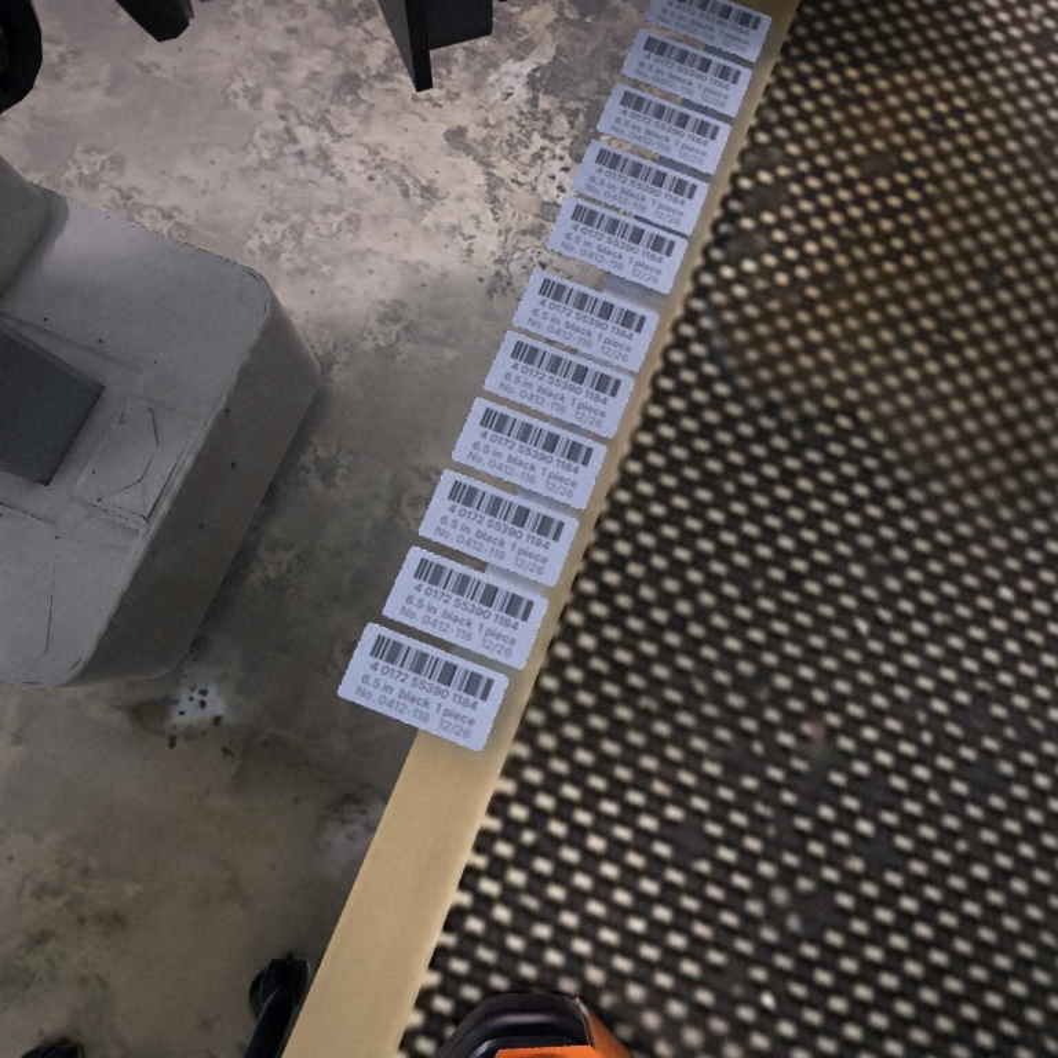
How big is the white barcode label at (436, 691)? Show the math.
Real size ~ 3.3 cm
Edges: (352, 658), (495, 715)
Apparent size = sqrt((495 - 352)**2 + (715 - 658)**2) = 154 px
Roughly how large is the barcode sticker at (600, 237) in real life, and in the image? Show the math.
Real size ~ 3.3 cm
Edges: (555, 220), (679, 268)
Apparent size = sqrt((679 - 555)**2 + (268 - 220)**2) = 133 px
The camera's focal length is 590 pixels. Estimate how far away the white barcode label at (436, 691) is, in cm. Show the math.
Depth = focal length * real size / apparent size = 590 * 3.3 / 154 = 12.6 cm
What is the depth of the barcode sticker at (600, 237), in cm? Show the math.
Depth = focal length * real size / apparent size = 590 * 3.3 / 133 = 14.6 cm
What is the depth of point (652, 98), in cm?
15.7
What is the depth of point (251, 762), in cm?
80.9
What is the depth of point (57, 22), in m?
1.009
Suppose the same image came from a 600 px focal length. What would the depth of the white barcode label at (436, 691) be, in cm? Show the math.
Depth = focal length * real size / apparent size = 600 * 3.3 / 154 = 12.9 cm
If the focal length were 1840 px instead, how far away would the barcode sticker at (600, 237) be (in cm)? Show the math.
Depth = focal length * real size / apparent size = 1840 * 3.3 / 133 = 45.7 cm
